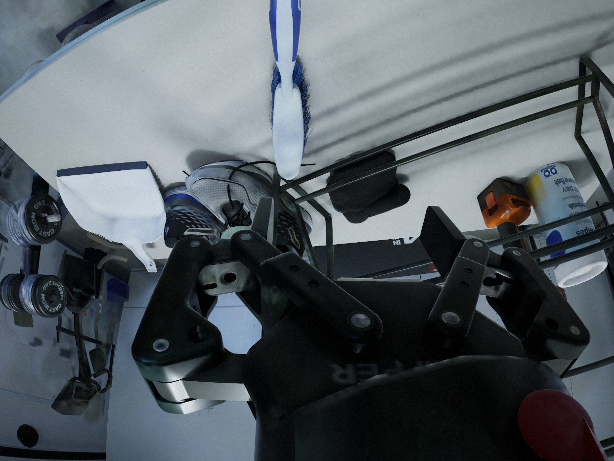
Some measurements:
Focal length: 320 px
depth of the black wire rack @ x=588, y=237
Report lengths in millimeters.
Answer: 218 mm
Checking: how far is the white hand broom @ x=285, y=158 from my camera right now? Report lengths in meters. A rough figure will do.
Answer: 0.40 m
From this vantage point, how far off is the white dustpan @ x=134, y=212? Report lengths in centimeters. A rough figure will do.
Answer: 63 cm
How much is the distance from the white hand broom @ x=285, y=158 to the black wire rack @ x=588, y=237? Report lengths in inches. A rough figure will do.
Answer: 14 in
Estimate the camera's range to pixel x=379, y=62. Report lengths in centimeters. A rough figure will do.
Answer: 34 cm
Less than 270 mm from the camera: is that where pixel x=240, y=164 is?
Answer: no
